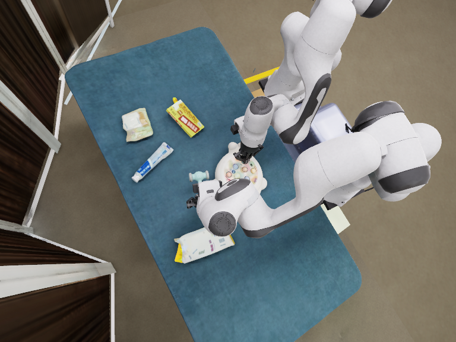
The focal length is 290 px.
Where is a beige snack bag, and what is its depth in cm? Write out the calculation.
Location: (137, 123)
Opposite edges: (124, 129), (149, 120)
Span in pixels = √((149 - 124)² + (129 - 120)²) = 27 px
True span ≈ 10.6 cm
Distance from the camera = focal length · true span / span in pixels = 290 · 10.6 / 27 = 113.9 cm
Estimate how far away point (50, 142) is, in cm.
169.2
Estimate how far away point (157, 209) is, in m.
1.119
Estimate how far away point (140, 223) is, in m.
1.092
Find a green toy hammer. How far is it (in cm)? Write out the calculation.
Location: (196, 177)
Opposite edges: (189, 178), (208, 175)
Span in pixels = √((208 - 189)² + (178 - 175)²) = 19 px
True span ≈ 7.2 cm
Distance from the camera = focal length · true span / span in pixels = 290 · 7.2 / 19 = 109.9 cm
